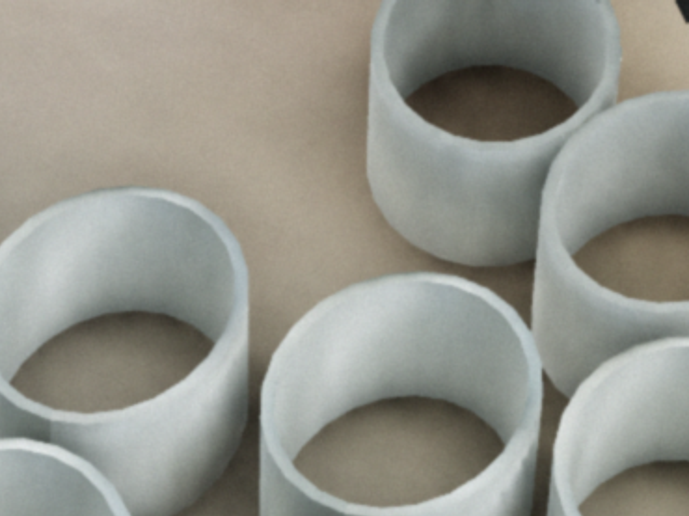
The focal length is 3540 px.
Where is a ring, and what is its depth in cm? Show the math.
Position in the image: (453, 336)
Edges: (260, 427), (536, 452)
Span in the image = sqrt((536 - 260)**2 + (452 - 427)**2) = 277 px
Actual span ~ 2.8 cm
Distance from the camera = focal length * actual span / span in the image = 3540 * 2.8 / 277 = 35.8 cm
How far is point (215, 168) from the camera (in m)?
0.402
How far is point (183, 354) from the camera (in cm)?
38.3
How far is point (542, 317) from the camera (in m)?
0.379
